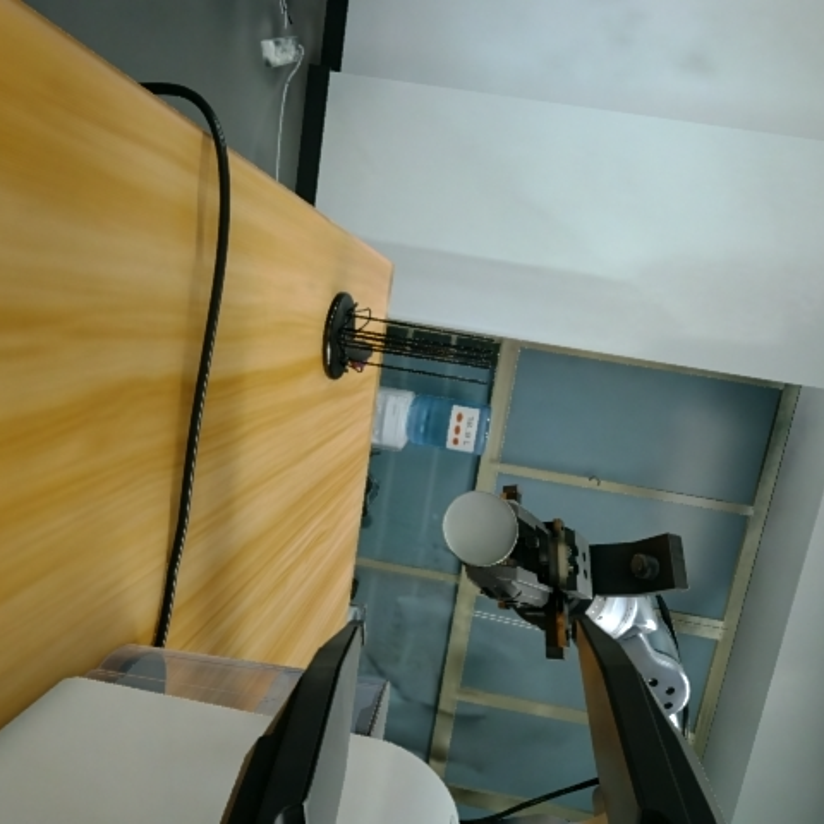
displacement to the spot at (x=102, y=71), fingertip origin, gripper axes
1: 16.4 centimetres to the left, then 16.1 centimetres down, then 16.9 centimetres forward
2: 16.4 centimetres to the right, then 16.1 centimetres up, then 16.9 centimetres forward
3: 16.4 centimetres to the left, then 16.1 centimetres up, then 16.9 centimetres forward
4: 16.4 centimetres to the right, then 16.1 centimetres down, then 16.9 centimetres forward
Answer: 3
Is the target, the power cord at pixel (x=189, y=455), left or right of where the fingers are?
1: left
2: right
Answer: 1
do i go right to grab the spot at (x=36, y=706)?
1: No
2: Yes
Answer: 1
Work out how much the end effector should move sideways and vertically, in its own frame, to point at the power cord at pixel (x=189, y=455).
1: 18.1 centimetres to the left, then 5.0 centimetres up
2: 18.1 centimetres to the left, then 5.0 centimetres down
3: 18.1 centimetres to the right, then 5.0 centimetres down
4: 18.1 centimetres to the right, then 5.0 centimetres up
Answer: 2
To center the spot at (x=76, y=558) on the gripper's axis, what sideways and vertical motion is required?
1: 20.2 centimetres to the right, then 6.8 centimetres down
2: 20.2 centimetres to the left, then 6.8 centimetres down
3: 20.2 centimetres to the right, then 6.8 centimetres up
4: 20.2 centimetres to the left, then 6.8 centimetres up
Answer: 2
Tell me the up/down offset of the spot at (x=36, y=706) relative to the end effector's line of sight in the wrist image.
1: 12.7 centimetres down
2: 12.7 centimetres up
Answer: 1
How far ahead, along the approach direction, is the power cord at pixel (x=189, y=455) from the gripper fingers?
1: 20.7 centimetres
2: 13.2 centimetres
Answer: 1
